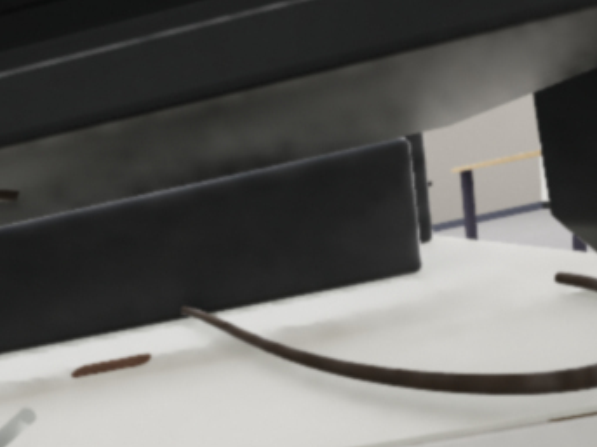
- Range to the point at 295,282?
A. 11.6 cm
B. 18.1 cm
C. 28.3 cm
D. 7.4 cm
- B
- Range to the point at 281,228?
A. 5.9 cm
B. 17.9 cm
C. 10.2 cm
- B
- Range to the point at 141,385?
A. 5.9 cm
B. 10.3 cm
C. 17.9 cm
D. 31.2 cm
- B
- Range to the point at 362,392?
A. 4.5 cm
B. 9.0 cm
C. 2.3 cm
- B
- Range to the point at 237,400?
A. 5.1 cm
B. 8.9 cm
- B
- Range to the point at 65,253?
A. 10.0 cm
B. 6.5 cm
C. 15.3 cm
- C
- Calculate the distance from the point at 298,327 to the point at 295,282.
A. 4.1 cm
B. 2.8 cm
- A
- What's the depth of the point at 298,327 in this frame?
A. 8.0 cm
B. 14.2 cm
- B
